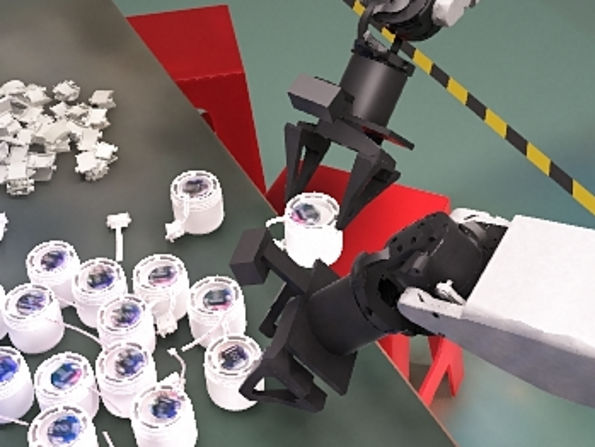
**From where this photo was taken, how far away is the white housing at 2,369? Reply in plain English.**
I'd estimate 85.4cm.

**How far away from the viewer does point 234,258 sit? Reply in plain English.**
It's about 75.9cm away.

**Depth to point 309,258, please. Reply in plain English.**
Point 309,258 sits about 89.9cm away.

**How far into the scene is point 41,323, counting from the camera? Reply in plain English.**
That's 90.6cm.

